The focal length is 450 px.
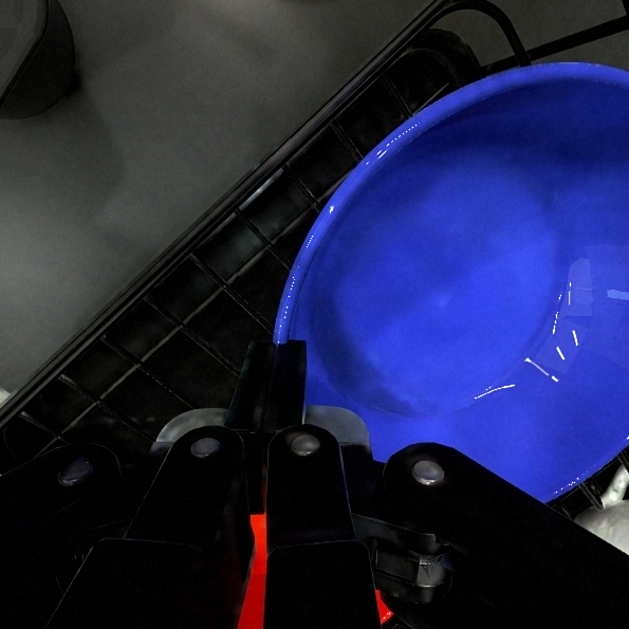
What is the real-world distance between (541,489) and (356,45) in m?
0.213

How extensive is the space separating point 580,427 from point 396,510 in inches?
5.23

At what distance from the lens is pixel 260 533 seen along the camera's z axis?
0.844 feet

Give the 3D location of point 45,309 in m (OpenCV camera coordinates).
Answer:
(-0.142, -0.003, 0.239)

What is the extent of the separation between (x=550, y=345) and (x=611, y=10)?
0.196 meters

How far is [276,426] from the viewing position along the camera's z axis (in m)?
0.080

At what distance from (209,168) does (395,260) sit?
4.89 inches

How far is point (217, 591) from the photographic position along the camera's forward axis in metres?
0.057

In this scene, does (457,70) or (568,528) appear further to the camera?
(457,70)

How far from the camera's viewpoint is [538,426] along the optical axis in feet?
0.571

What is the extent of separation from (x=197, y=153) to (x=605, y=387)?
20.6 cm

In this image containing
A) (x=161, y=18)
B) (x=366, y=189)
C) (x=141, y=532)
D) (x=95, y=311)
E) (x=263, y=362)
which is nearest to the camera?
(x=141, y=532)

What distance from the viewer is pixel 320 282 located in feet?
0.497

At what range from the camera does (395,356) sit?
0.558 feet

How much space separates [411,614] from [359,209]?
111 millimetres

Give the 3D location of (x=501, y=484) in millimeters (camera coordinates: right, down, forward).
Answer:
(26, 24, 63)

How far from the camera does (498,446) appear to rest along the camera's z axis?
6.88 inches

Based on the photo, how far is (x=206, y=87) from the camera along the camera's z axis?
0.218 metres

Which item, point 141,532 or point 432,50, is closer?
point 141,532

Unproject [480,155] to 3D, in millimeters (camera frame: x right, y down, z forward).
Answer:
(54, -51, 148)

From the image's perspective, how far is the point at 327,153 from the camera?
0.712 ft

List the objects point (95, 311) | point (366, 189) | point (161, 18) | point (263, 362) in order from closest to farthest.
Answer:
point (263, 362) < point (366, 189) < point (161, 18) < point (95, 311)

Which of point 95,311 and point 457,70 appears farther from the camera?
point 95,311
